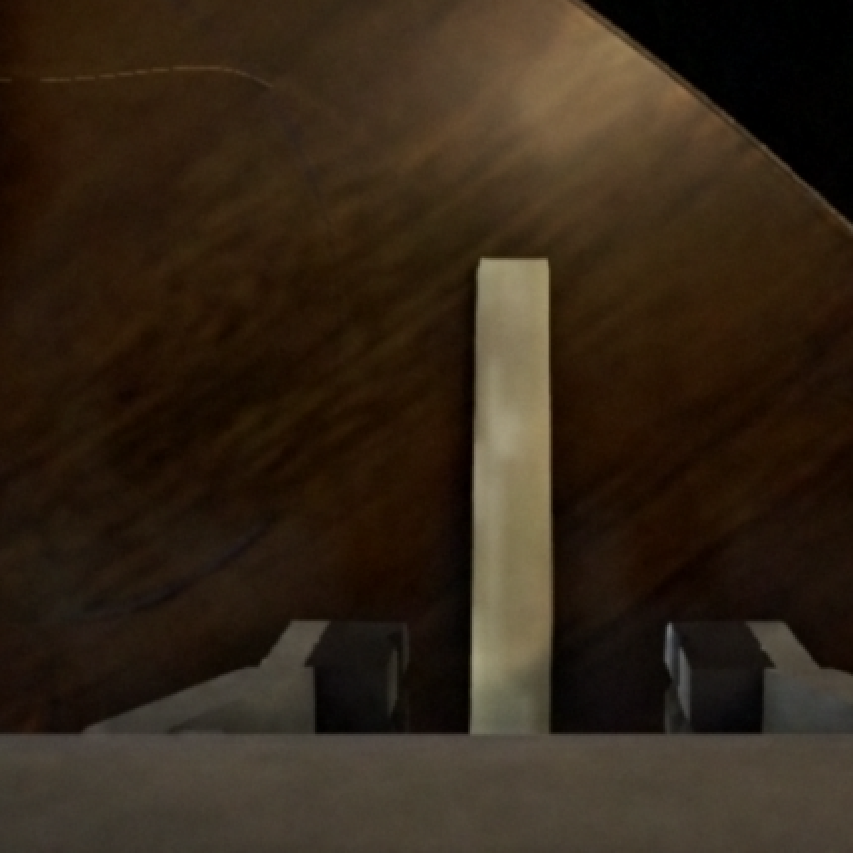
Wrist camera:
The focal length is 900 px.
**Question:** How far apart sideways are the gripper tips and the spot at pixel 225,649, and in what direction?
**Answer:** Left: 2 inches.

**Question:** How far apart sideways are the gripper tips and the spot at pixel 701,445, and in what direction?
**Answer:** Right: 1 inch.

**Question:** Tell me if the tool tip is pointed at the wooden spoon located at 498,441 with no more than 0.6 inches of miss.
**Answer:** No.

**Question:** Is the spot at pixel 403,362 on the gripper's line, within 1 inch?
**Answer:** No.

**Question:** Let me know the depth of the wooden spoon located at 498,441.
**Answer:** 5 inches.

